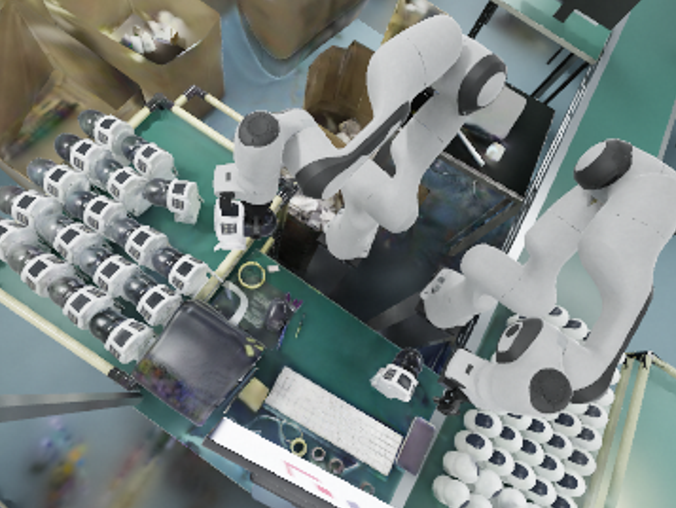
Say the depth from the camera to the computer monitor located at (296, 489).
61.1 cm.
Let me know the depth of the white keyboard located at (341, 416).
104.2 cm.
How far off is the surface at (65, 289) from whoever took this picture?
83.4 cm.
